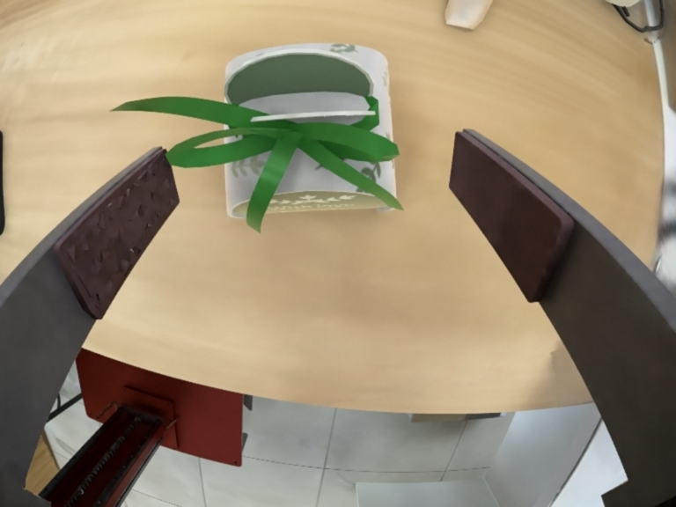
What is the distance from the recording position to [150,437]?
61.6cm

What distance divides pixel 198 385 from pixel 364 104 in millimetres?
836

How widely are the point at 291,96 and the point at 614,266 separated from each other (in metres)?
0.090

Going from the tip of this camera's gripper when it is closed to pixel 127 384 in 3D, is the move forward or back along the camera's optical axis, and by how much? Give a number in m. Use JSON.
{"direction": "forward", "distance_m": 0.639}

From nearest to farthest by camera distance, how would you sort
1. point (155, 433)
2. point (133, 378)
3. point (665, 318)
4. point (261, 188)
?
point (665, 318) < point (261, 188) < point (155, 433) < point (133, 378)

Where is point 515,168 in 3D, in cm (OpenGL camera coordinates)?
(4.0, 1.9, -6.3)

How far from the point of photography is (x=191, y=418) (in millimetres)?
749

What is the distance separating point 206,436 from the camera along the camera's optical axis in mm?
758

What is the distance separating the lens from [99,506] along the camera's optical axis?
0.362 metres

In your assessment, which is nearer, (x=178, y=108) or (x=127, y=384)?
(x=178, y=108)

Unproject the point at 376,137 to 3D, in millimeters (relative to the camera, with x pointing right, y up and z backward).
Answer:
(10, 29, -77)

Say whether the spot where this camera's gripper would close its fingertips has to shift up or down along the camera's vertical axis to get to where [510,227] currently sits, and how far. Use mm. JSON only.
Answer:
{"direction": "down", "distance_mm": 22}

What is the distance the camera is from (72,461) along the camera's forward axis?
0.432m

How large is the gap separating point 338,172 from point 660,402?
9.2cm

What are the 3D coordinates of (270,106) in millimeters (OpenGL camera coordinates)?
(-20, 43, -87)

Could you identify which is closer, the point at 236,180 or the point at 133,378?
the point at 236,180

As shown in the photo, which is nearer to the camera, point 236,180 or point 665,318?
point 665,318

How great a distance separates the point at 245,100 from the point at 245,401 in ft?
3.204

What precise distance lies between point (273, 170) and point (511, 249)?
0.220ft

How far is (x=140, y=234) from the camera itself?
73mm

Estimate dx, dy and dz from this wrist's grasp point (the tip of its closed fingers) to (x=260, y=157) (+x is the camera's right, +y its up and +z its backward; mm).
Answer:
(-16, 2, -2)

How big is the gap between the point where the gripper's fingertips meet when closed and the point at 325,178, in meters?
0.008

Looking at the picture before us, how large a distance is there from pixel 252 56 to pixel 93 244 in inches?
3.21

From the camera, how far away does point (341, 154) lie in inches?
3.62

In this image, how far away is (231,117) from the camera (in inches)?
2.90

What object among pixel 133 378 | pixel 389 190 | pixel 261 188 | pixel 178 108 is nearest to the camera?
pixel 178 108

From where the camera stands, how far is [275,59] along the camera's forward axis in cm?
6.9
